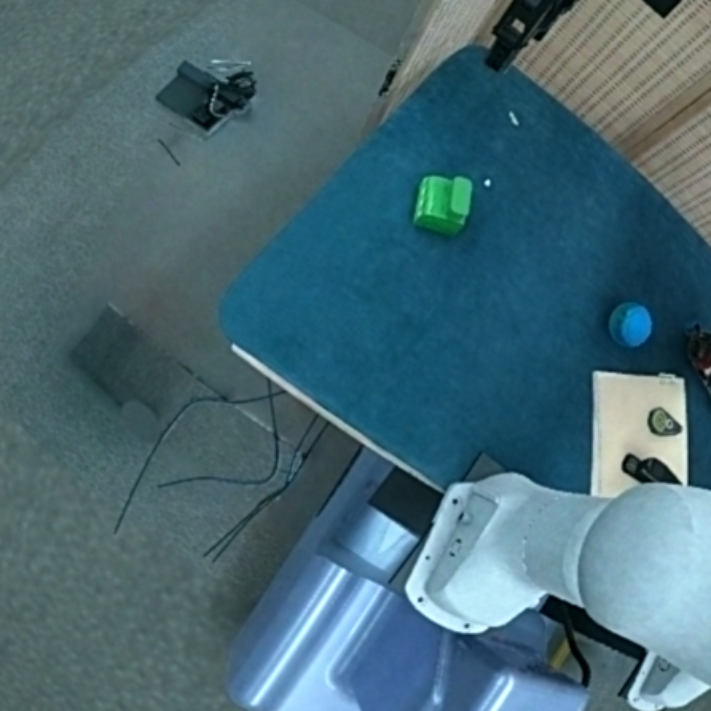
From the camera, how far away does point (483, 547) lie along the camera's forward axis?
1.497 ft

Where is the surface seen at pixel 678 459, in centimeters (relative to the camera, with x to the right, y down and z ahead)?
(53.4, 19.2, 62.7)

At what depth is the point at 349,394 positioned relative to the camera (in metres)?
0.544

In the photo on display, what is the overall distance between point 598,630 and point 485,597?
505mm

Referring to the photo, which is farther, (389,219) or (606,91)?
(606,91)

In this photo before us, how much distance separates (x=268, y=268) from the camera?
1.796ft

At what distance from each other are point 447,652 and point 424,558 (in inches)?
9.86

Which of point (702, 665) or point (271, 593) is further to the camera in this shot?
point (271, 593)

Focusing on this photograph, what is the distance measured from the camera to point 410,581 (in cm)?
51.2

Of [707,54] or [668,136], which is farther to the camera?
[668,136]

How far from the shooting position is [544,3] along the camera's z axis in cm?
22.6

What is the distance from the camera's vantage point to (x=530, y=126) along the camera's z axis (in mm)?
681

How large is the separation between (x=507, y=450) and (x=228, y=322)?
386mm

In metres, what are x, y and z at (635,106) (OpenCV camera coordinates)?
(0.660, -0.582, 0.830)

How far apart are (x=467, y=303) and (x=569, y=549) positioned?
0.349m

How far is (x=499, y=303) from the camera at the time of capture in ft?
1.990

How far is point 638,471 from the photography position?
0.595 m

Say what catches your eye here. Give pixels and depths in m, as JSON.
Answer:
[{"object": "green toy block", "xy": [440, 200], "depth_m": 0.573}, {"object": "blue ball", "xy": [624, 332], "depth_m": 0.594}, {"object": "dark grey electronics", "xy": [177, 94], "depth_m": 1.285}]
